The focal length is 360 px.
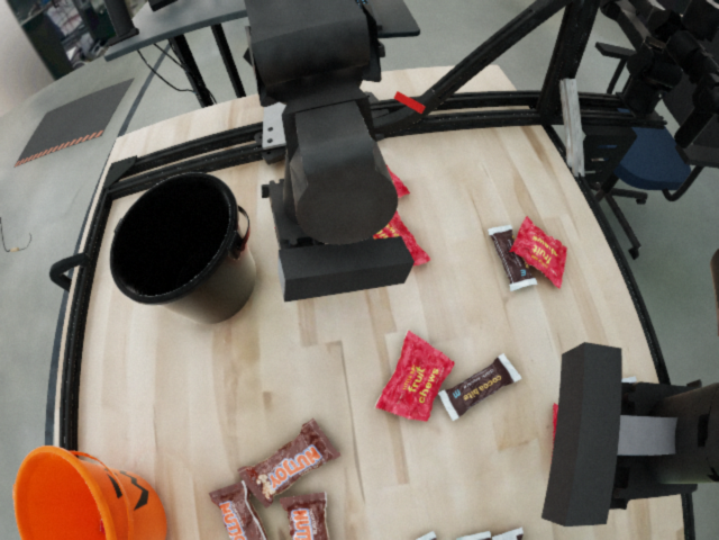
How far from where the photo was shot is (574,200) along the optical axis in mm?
430

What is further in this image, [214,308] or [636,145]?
[636,145]

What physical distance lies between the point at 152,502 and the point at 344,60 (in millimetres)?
430

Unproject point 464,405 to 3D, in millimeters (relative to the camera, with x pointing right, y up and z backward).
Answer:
(101, -130, -320)

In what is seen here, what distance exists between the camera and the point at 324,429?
13.01 inches

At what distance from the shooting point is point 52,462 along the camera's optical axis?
0.230 meters

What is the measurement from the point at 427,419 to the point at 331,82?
29.3 centimetres

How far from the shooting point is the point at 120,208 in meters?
0.489

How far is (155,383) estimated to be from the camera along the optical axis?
360 millimetres

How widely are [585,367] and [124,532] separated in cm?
36.7

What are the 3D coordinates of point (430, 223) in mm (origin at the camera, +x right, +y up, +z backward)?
(86, 56, -428)

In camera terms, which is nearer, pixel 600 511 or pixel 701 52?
pixel 600 511

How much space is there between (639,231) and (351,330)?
1.710 metres

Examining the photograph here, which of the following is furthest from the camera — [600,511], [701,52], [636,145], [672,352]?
[672,352]

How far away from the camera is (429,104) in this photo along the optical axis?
449mm

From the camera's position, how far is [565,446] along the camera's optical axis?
141 millimetres

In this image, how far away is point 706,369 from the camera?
1.035 metres
